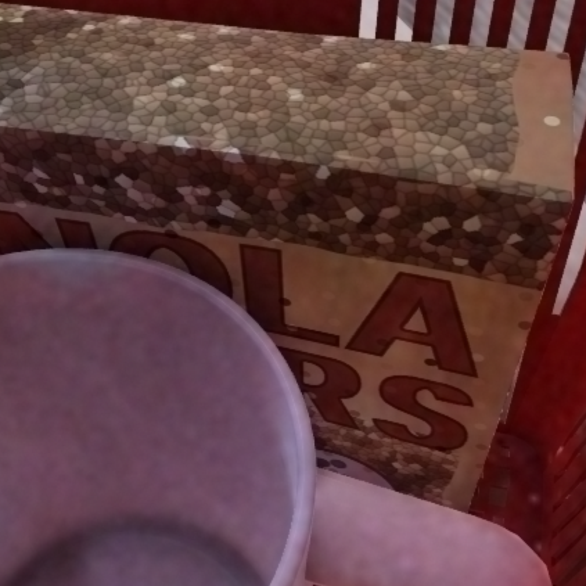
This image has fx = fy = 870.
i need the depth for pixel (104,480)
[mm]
191
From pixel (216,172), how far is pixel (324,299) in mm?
30
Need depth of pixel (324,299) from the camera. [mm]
140
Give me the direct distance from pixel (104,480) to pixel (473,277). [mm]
104
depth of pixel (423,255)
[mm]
125
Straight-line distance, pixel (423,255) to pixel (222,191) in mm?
30
